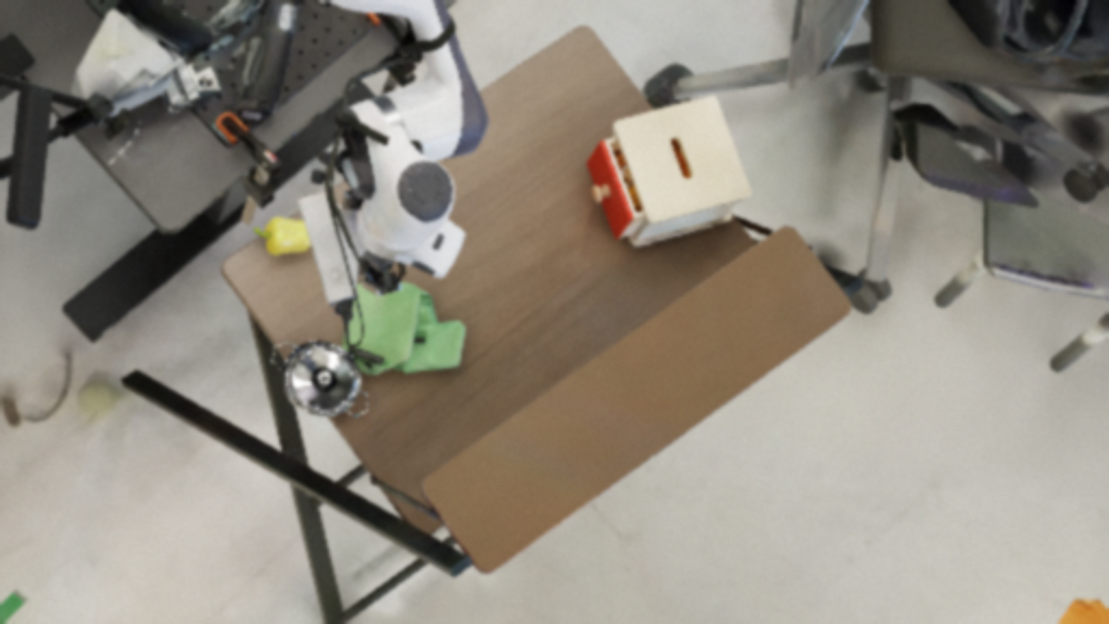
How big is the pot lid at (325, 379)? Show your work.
Physical span ≈ 9.9 cm
Endpoints: (285, 379), (361, 379)
Apparent span = 361 - 285 = 76 px
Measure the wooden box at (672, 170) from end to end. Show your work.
Physical span ≈ 20.1 cm
Endpoints: (591, 193), (736, 153)
Apparent span = sqrt((736 - 591)^2 + (193 - 153)^2) = 150 px
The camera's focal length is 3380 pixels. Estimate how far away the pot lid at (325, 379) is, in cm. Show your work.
Depth = focal length * physical span / apparent span = 3380 * 9.9 / 76 = 440.3 cm
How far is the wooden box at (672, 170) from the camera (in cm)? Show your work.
Depth = focal length * physical span / apparent span = 3380 * 20.1 / 150 = 452.9 cm
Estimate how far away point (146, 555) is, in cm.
503.4
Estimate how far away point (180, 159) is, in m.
4.468
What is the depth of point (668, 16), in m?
5.474
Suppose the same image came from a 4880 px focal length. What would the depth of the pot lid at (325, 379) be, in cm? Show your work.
Depth = focal length * physical span / apparent span = 4880 * 9.9 / 76 = 635.7 cm
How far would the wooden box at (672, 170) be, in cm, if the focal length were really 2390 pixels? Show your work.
Depth = focal length * physical span / apparent span = 2390 * 20.1 / 150 = 320.3 cm
